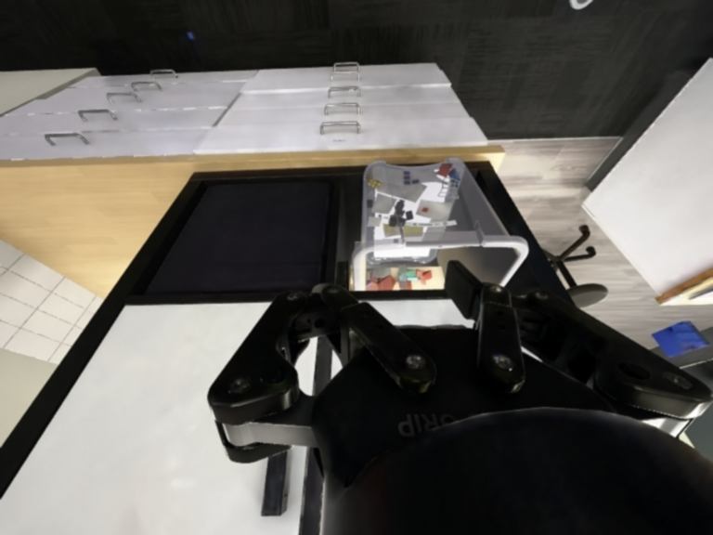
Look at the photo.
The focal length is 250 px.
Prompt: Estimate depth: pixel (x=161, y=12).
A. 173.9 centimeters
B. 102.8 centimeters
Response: B

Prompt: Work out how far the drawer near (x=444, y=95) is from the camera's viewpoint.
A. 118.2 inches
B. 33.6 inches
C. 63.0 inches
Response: B

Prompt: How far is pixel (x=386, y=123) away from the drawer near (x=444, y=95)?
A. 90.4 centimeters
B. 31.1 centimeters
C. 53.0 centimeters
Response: B

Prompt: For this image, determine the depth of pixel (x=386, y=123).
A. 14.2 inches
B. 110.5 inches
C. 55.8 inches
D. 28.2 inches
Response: D

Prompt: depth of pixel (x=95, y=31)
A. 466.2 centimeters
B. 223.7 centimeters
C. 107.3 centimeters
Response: C

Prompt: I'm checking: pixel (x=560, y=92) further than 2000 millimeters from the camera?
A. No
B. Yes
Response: A

